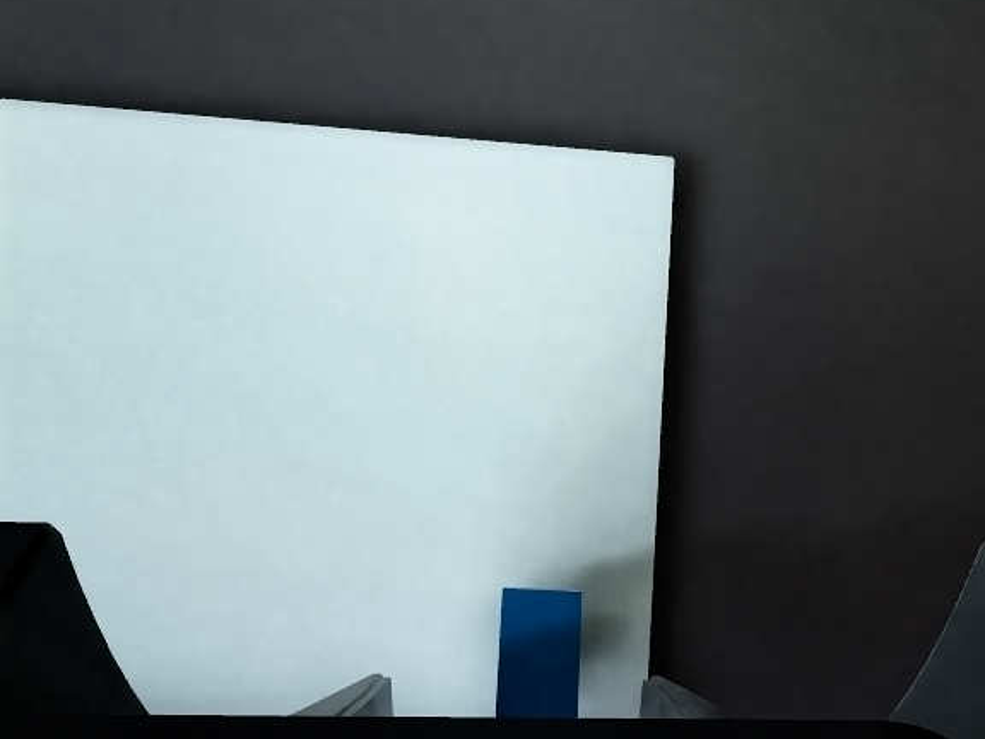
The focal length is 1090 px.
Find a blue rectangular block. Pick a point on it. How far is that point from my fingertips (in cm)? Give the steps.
Where the fingertips would meet: at (516, 701), depth ≈ 15.5 cm
Blue rectangular block: at (532, 649), depth ≈ 15.8 cm
Ahead = object depth - fingertip depth = 15.8 - 15.5 = 0.3 cm
Right of the fingertips ≈ 0.2 cm
Down from the fingertips ≈ -0.6 cm
Distance = √(ahead² + right² + down²) = √(0.3² + 0.2² + (-0.6)²) = 0.7 cm
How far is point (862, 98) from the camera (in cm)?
22.0
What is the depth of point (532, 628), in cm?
15.8
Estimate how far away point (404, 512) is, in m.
0.188
